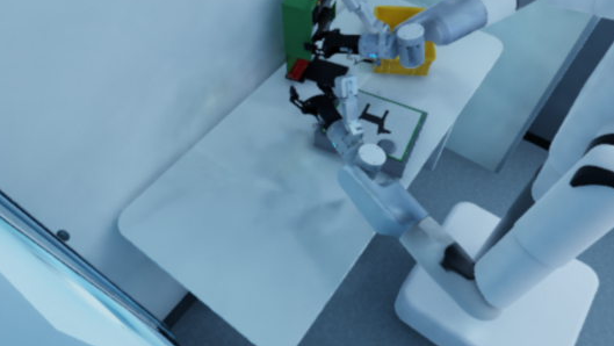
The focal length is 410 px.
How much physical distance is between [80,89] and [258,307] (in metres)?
0.548

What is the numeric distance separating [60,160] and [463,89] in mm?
1051

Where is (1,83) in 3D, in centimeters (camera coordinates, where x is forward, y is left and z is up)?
(63.0, 47.0, 13.8)

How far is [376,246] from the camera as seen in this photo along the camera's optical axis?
1.731m

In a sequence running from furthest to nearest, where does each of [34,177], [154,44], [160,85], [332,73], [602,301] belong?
1. [602,301]
2. [332,73]
3. [160,85]
4. [154,44]
5. [34,177]

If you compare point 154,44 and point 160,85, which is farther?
point 160,85

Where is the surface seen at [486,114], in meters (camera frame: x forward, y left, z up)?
(1.729, -0.759, 0.246)

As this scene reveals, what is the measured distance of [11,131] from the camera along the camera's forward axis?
0.680 m

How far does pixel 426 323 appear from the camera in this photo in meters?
1.355

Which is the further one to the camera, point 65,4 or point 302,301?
point 302,301

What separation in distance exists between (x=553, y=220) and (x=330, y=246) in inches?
18.88

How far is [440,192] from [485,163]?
27.0cm

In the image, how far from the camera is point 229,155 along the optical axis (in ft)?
3.564

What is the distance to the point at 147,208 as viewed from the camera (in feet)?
3.279

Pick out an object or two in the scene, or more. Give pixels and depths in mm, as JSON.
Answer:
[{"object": "slab", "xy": [398, 172], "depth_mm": 1022}]

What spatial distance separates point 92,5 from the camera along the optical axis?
687 millimetres

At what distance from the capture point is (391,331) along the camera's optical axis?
5.058ft

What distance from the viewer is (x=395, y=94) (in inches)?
47.32
